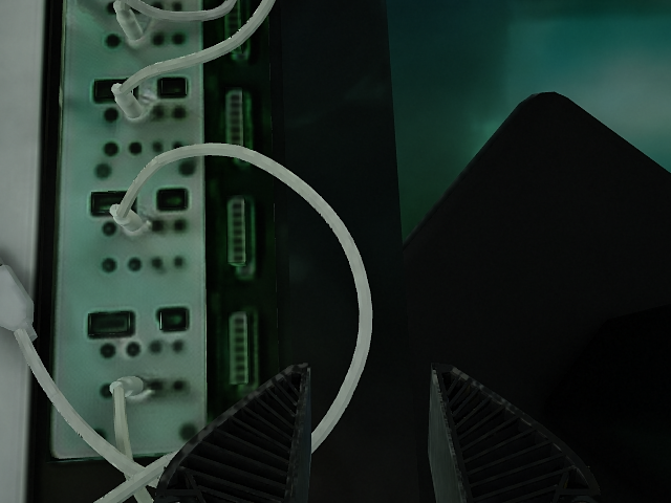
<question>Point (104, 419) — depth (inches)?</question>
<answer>around 9.6 in</answer>
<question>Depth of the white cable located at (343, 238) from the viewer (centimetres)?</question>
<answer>around 19.2 cm</answer>
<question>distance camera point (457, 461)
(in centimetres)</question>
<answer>around 11.4 cm</answer>
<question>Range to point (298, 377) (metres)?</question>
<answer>around 0.142 m</answer>
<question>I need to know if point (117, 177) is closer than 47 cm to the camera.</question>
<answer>yes</answer>
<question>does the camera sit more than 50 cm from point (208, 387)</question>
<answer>no</answer>
